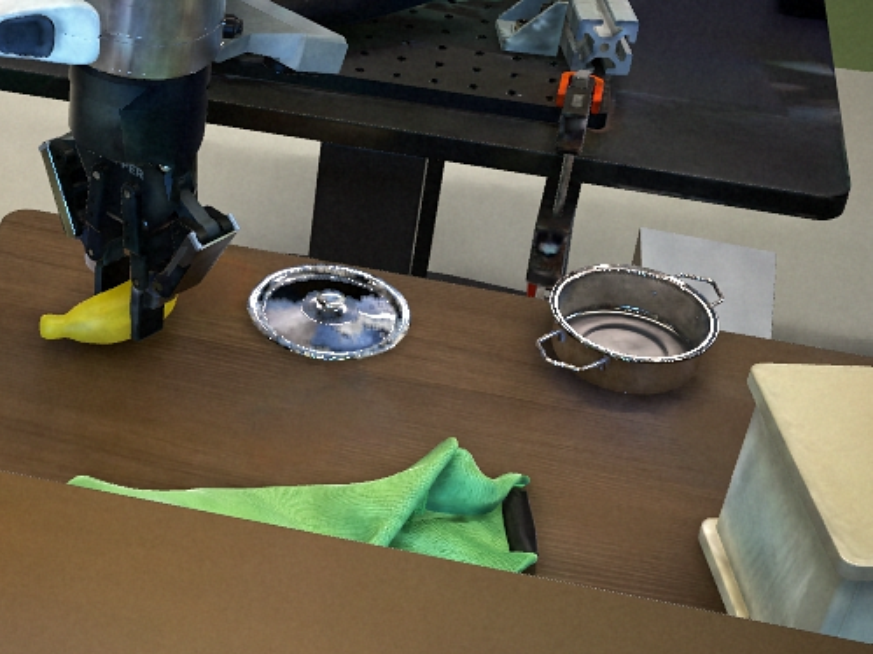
To fit around the silver pot seen at (621, 350), the fingers should spread 94 mm.
Relative to the camera, the silver pot lid seen at (296, 315) sits at a depth of 1106 mm.
The range from the camera to the silver pot seen at (621, 350) is 1102 mm.
The range from the camera to the toy banana seen at (91, 326) is 1057 mm.
